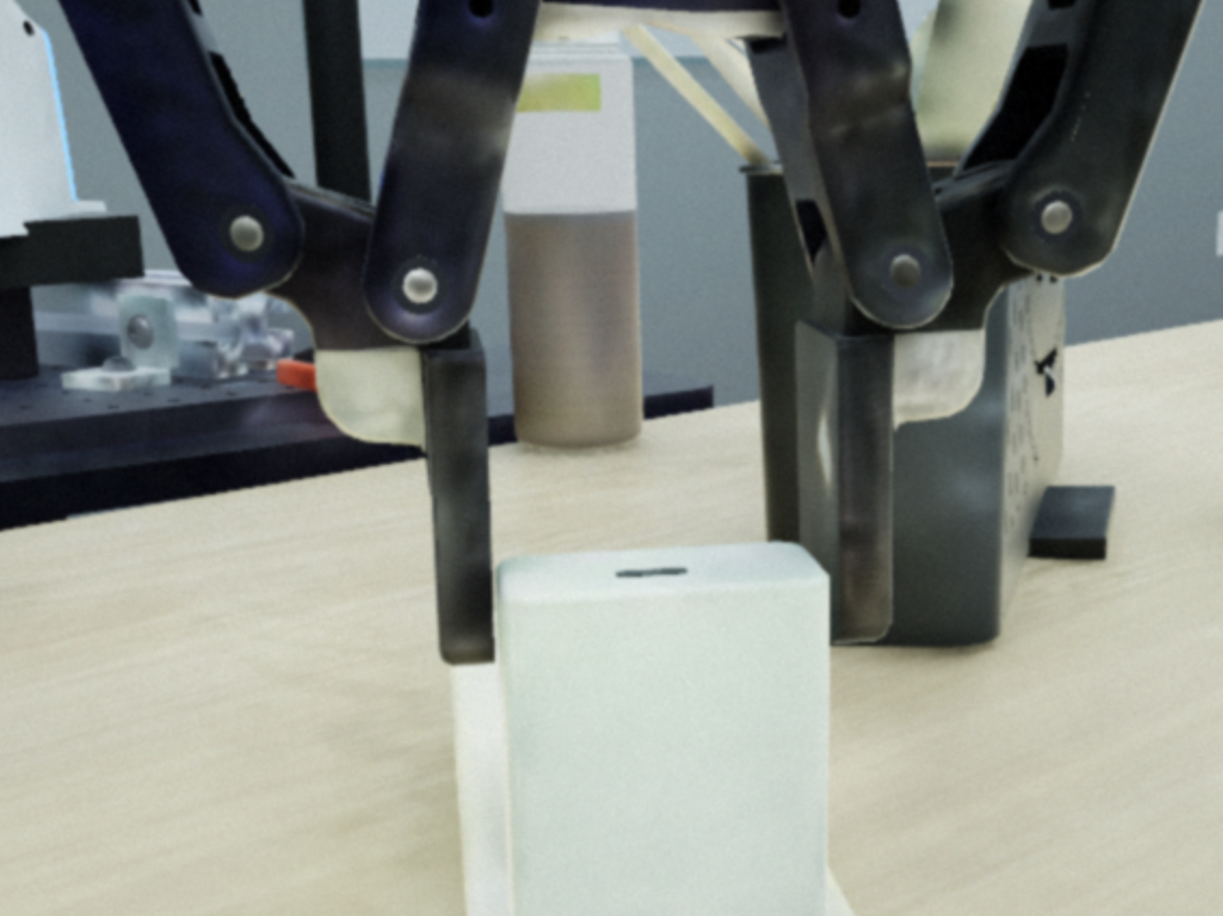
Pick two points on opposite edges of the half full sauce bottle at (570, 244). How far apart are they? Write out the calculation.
Real size ~ 14.0 cm
Edges: (564, 45), (577, 448)
Apparent size = sqrt((577 - 564)**2 + (448 - 45)**2) = 403 px
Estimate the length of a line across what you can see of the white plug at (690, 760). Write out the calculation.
Real size ~ 3.8 cm
Edges: (503, 768), (827, 755)
Apparent size = sqrt((827 - 503)**2 + (768 - 755)**2) = 324 px
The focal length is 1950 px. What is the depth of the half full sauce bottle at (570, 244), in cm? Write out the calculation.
Depth = focal length * real size / apparent size = 1950 * 14.0 / 403 = 67.7 cm
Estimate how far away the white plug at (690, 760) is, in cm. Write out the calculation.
Depth = focal length * real size / apparent size = 1950 * 3.8 / 324 = 22.9 cm
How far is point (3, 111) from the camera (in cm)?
79.8
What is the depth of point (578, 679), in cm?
22.1
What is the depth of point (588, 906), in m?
0.229
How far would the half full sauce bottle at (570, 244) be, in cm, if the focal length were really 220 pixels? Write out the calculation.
Depth = focal length * real size / apparent size = 220 * 14.0 / 403 = 7.6 cm
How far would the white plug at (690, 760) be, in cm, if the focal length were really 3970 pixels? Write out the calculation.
Depth = focal length * real size / apparent size = 3970 * 3.8 / 324 = 46.6 cm
